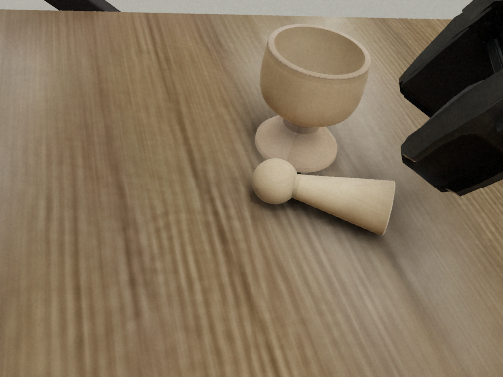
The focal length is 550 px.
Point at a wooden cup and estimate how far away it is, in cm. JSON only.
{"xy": [296, 77], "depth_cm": 23.2}
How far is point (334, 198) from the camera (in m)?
0.233
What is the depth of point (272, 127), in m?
0.273
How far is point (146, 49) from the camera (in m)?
0.326
